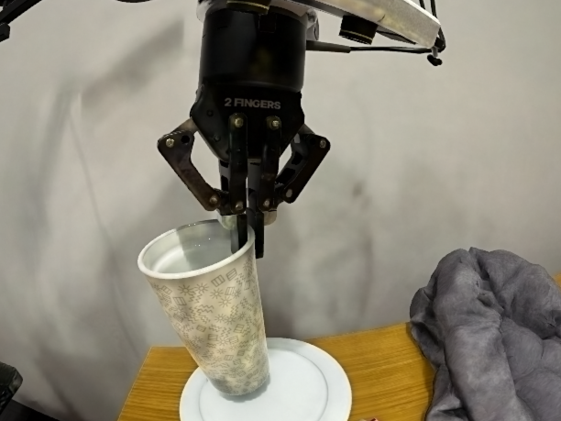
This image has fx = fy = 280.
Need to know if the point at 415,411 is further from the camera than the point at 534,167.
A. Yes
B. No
B

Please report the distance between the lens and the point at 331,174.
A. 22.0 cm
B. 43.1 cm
B

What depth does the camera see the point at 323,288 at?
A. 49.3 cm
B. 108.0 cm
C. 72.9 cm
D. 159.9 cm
A

